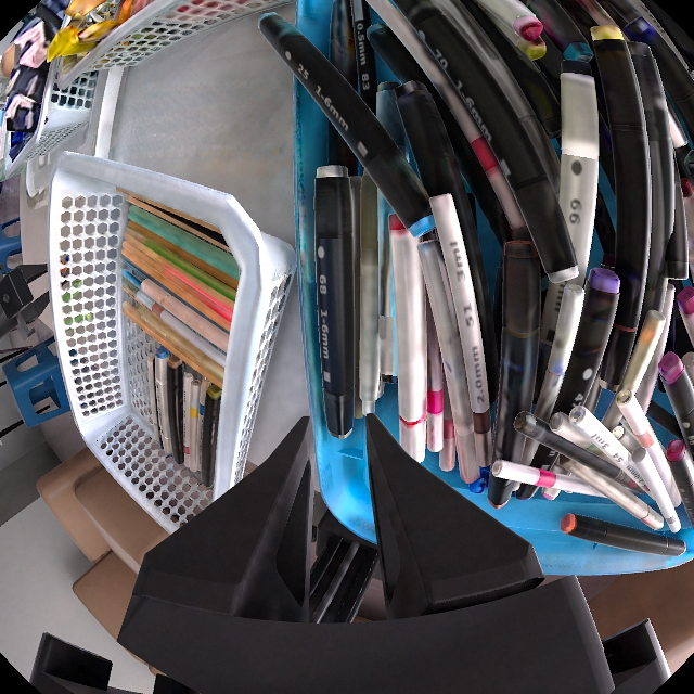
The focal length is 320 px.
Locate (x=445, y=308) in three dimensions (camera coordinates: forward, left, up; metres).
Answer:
(0.131, -0.042, 0.016)

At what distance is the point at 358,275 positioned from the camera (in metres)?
0.159

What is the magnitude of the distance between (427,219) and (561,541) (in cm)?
25.3

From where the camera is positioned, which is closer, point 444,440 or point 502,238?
point 502,238

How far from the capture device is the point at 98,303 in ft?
1.017

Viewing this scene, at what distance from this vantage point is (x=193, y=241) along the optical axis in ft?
0.659

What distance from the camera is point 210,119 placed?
0.174 m

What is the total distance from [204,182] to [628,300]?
25.7 cm

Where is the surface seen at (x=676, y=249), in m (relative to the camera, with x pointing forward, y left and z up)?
(0.067, -0.120, 0.035)

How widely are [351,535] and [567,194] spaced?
572 millimetres

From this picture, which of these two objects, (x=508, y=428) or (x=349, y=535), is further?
(x=349, y=535)

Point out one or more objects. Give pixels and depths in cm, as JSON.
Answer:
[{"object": "white marker", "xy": [409, 316], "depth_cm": 13.6}, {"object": "white basket", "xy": [257, 296], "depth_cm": 11.2}, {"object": "thick black marker", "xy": [334, 248], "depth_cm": 14.2}]

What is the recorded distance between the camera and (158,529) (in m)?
1.132

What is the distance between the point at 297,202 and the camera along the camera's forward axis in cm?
14.8

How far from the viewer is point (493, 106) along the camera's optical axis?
0.266 ft

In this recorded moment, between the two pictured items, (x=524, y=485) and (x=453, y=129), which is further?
(x=524, y=485)

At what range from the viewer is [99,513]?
1.093 meters
